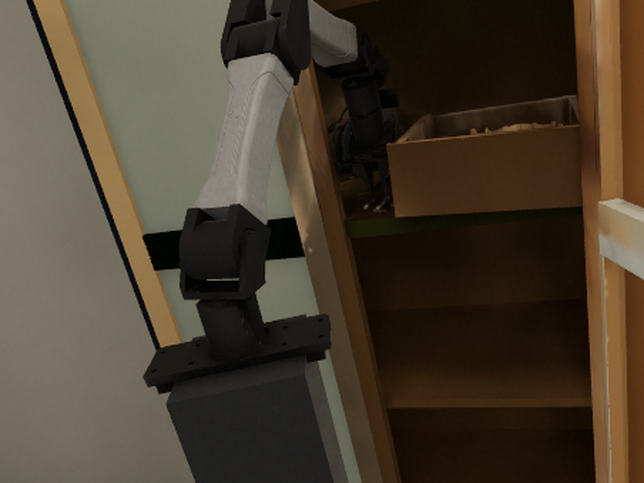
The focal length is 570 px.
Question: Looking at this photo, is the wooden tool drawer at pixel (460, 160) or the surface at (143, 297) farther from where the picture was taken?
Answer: surface at (143, 297)

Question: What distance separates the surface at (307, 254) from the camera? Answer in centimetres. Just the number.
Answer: 105.5

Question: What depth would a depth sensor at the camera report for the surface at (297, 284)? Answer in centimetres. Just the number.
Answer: 110.0

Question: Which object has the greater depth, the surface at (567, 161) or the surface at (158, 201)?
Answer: surface at (158, 201)

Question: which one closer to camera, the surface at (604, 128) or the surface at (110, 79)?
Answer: surface at (604, 128)

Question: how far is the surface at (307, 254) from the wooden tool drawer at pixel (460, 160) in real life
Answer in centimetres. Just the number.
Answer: 33.2

